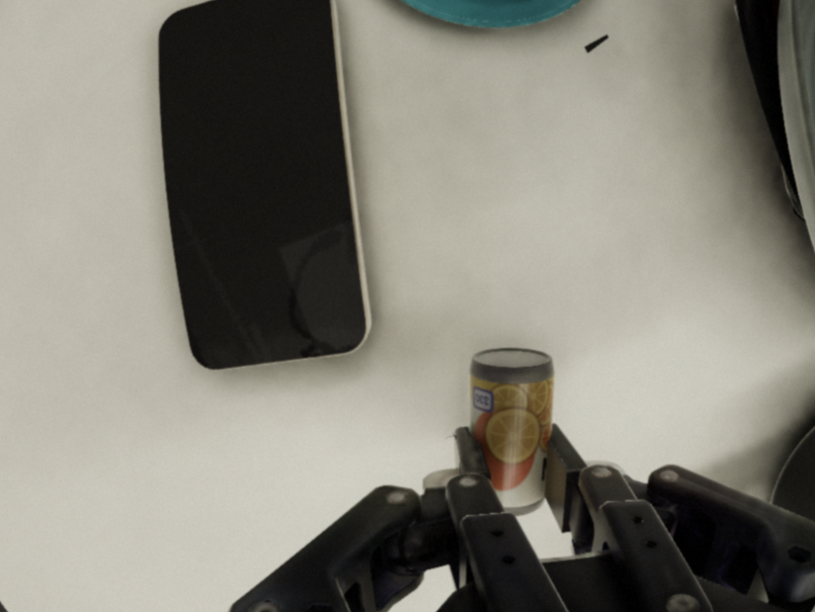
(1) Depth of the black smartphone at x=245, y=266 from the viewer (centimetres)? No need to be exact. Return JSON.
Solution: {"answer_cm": 17}
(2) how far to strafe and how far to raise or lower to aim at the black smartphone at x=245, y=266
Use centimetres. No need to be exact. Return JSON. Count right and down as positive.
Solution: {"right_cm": -9, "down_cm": -7}
